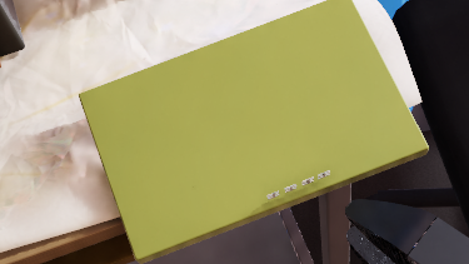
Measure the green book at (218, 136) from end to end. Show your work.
Real span ≈ 20.3 cm
Opposite edges: (107, 179), (390, 71)
Span in pixels = sqrt((390 - 107)^2 + (179 - 71)^2) = 303 px
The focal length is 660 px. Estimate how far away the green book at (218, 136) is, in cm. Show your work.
Distance from the camera = focal length * real span / span in pixels = 660 * 20.3 / 303 = 44.2 cm
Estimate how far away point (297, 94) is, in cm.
44.9
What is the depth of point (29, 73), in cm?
50.5
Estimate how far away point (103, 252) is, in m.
0.561
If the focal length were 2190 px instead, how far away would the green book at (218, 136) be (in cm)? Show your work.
Distance from the camera = focal length * real span / span in pixels = 2190 * 20.3 / 303 = 146.7 cm
